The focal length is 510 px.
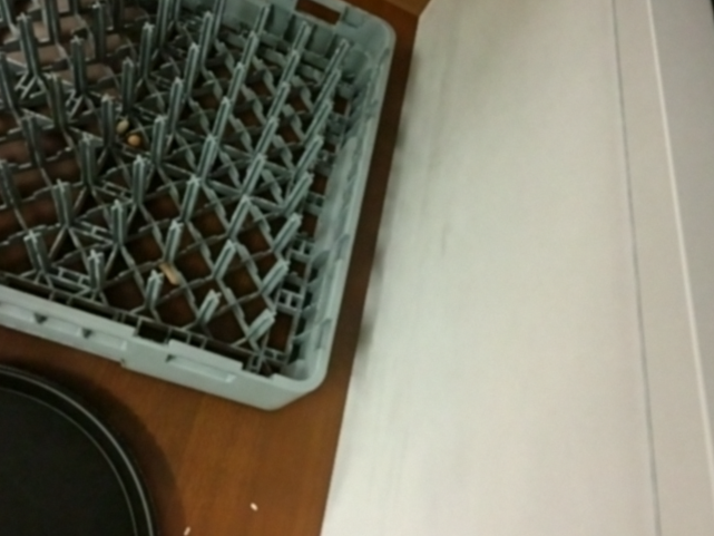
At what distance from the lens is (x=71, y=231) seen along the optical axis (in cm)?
48.6

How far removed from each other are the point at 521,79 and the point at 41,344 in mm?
494

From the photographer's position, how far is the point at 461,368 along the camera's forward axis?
38.2cm

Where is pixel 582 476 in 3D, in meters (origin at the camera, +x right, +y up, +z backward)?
(0.104, -0.097, -0.258)

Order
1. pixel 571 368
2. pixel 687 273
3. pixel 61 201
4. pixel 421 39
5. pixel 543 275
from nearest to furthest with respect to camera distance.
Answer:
pixel 687 273, pixel 571 368, pixel 543 275, pixel 61 201, pixel 421 39

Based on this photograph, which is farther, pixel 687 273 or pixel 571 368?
pixel 571 368

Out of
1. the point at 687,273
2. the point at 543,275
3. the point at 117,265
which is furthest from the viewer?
the point at 117,265

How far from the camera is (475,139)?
49.4 cm

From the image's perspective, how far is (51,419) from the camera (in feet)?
1.434

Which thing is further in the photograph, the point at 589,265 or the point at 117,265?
the point at 117,265

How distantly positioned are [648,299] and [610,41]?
19.1cm

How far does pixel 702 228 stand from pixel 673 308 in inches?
1.85

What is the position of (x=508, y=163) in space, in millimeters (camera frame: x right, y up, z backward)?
(119, 84, -422)

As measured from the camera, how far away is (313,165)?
25.05 inches

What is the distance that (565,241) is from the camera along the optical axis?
1.071 feet

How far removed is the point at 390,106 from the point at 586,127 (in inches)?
17.55

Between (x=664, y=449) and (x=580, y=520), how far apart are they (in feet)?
0.172

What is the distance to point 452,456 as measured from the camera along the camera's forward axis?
0.356 m

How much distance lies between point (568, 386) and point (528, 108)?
0.771ft

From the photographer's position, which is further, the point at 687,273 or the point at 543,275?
the point at 543,275

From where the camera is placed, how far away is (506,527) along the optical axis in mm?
291

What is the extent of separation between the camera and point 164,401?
0.486 m

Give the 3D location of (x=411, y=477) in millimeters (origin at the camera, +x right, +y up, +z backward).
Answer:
(38, -154, -393)
